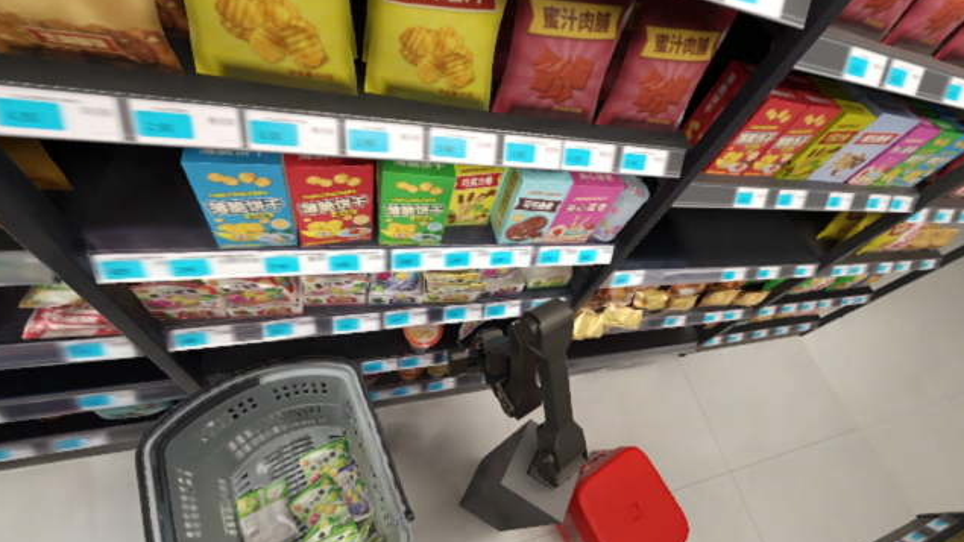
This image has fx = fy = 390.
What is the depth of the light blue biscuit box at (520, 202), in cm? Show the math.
Physical span ≈ 9.8 cm
Edge pixels: (499, 195), (555, 215)
Apparent span = √((555 - 499)² + (215 - 195)²) = 59 px
Depth = focal length × physical span / apparent span = 390 × 9.8 / 59 = 64.8 cm
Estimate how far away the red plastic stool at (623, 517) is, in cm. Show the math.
Physical span ≈ 32.9 cm
Edge pixels: (560, 536), (676, 503)
Apparent span = √((676 - 560)² + (536 - 503)²) = 121 px
Depth = focal length × physical span / apparent span = 390 × 32.9 / 121 = 106.0 cm
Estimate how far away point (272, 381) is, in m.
0.84
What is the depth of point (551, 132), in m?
0.50
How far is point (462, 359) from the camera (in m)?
0.88
